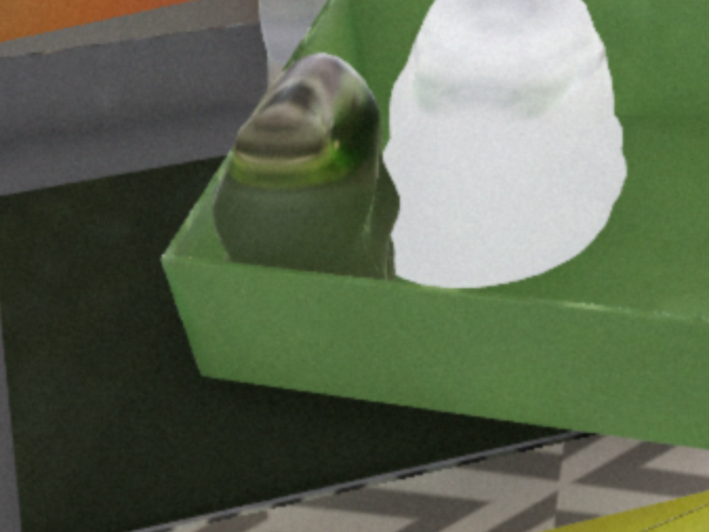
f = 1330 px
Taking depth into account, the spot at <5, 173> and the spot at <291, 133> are 199 millimetres apart.
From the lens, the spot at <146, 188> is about 453 millimetres away.
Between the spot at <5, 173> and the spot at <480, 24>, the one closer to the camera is the spot at <480, 24>.
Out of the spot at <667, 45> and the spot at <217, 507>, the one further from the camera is the spot at <667, 45>.
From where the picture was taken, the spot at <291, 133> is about 328 millimetres away.
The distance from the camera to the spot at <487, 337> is 337 millimetres.
